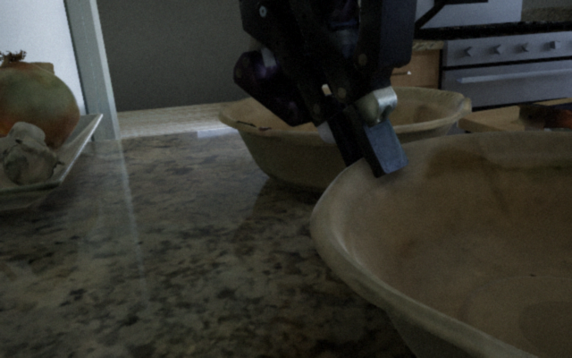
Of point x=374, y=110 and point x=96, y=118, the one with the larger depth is point x=96, y=118.
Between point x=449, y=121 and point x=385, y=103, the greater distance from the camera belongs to point x=449, y=121.
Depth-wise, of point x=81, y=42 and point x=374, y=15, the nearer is point x=374, y=15.
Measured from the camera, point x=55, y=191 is 40.5 cm away.
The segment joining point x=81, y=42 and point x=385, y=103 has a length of 173.1 cm.
